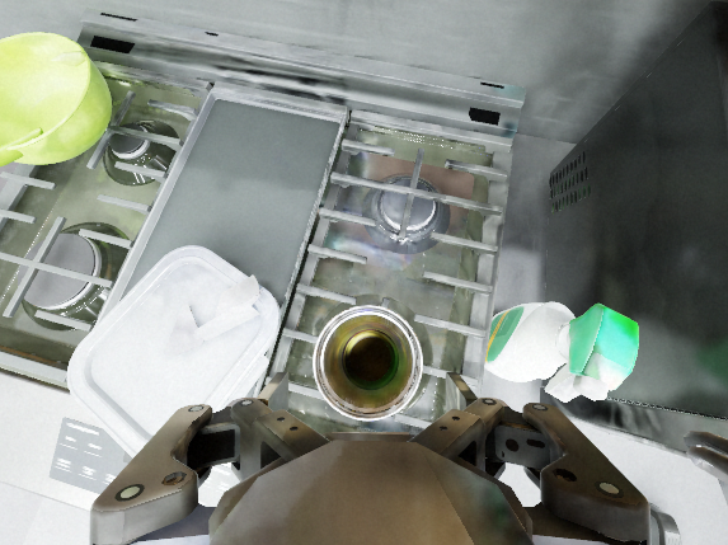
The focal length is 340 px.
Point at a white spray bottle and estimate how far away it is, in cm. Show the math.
Location: (508, 351)
Opposite edges: (523, 382), (535, 303)
Size in pixels = √((535 − 523)² + (382 − 303)²) = 80 px
True size ≈ 9.4 cm
Distance = focal length × true size ÷ size in pixels = 340 × 9.4 ÷ 80 = 40.0 cm
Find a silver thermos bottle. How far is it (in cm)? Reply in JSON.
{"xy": [370, 379], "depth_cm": 39.3}
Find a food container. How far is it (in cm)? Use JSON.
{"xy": [186, 339], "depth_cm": 36.9}
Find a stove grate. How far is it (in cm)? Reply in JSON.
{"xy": [480, 297], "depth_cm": 45.0}
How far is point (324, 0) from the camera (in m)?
0.470
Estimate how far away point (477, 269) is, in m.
0.464
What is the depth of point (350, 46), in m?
0.530
